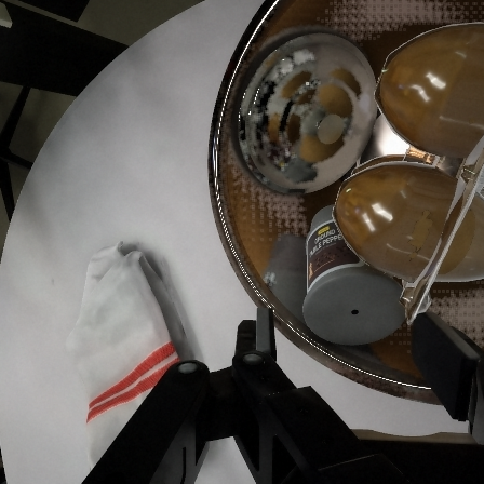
Q: Distance from the end of the fingers to pixel x=243, y=86, please.
A: about 0.127 metres
Q: How far apart are the fingertips and pixel x=370, y=155?
A: about 0.121 metres
